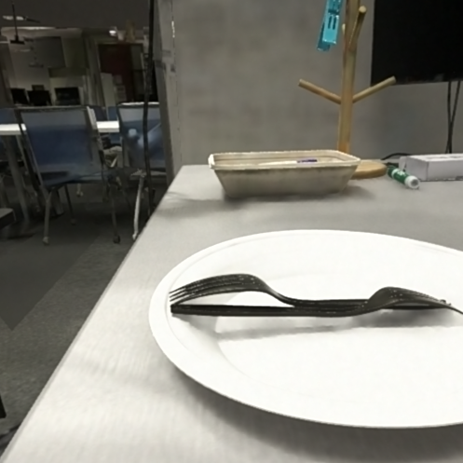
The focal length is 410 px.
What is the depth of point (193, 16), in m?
1.31
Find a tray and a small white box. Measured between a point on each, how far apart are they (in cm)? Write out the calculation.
Tray: at (288, 176), depth ≈ 58.4 cm
Small white box: at (450, 170), depth ≈ 70.1 cm
Offset in the image plane ≈ 29.3 cm
Depth offset = 70.1 - 58.4 = 11.7 cm
Distance = √(offset in the image plane² + depth offset²) = √(29.3² + 11.7²) = 31.5 cm
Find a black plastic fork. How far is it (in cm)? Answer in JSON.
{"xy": [388, 299], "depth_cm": 24.0}
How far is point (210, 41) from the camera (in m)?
1.34
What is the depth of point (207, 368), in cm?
17.3
